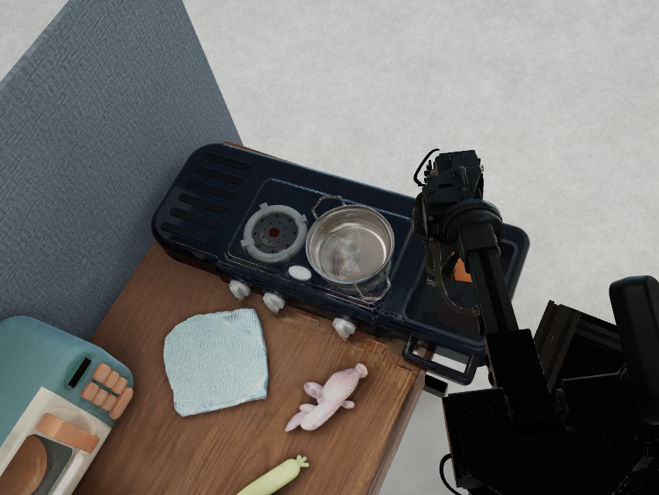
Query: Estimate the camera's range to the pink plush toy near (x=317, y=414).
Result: 0.713 meters
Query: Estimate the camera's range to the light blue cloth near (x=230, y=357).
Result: 0.773 meters
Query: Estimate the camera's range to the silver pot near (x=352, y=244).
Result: 0.763 meters
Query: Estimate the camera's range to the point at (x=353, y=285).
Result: 0.718 meters
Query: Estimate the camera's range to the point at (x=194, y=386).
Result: 0.762 meters
